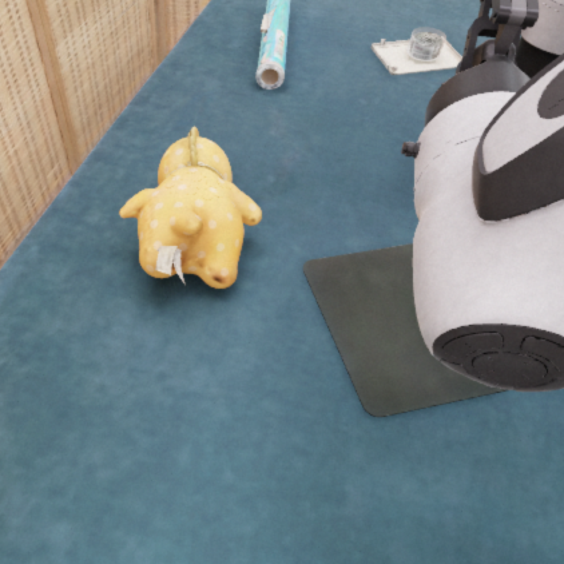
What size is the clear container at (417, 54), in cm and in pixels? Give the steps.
True size: about 5.6 cm
Edge pixels: (410, 39), (442, 49)
Apparent size = sqrt((442 - 410)^2 + (49 - 39)^2) = 34 px
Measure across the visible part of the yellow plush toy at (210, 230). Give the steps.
True size: about 12.1 cm
Edge pixels: (156, 188), (240, 254)
Apparent size = sqrt((240 - 156)^2 + (254 - 188)^2) = 107 px
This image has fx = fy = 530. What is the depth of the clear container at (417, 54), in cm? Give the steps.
Distance = focal length * true size / apparent size = 530 * 5.6 / 34 = 87.3 cm
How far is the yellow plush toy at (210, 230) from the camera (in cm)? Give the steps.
Distance = focal length * true size / apparent size = 530 * 12.1 / 107 = 59.9 cm
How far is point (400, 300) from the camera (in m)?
0.61
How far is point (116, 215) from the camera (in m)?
0.69
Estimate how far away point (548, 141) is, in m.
0.22
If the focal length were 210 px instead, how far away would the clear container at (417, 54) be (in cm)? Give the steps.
Distance = focal length * true size / apparent size = 210 * 5.6 / 34 = 34.6 cm
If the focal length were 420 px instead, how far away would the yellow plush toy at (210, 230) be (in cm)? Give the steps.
Distance = focal length * true size / apparent size = 420 * 12.1 / 107 = 47.5 cm
